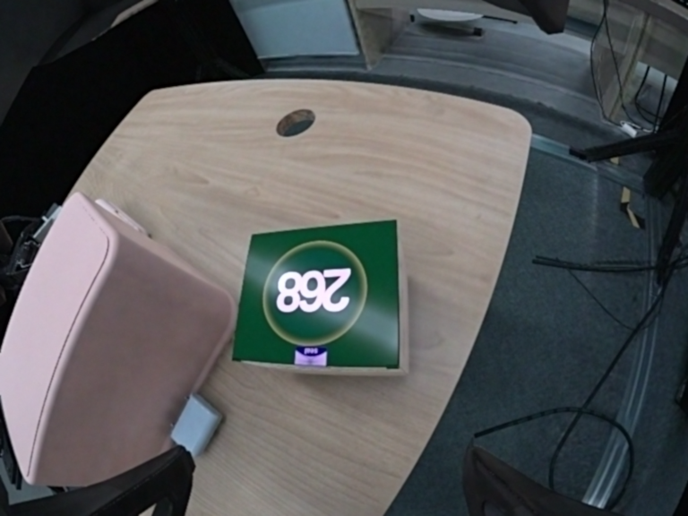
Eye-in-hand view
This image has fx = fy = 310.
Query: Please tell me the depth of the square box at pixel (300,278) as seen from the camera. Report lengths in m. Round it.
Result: 0.15 m or so.
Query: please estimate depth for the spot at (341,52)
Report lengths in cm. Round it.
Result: 125 cm, roughly.
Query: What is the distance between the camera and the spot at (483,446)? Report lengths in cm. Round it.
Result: The camera is 60 cm from the spot at (483,446).
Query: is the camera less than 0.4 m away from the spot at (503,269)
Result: no
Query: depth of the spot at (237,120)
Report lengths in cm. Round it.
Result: Roughly 36 cm.
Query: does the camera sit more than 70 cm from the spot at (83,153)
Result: yes
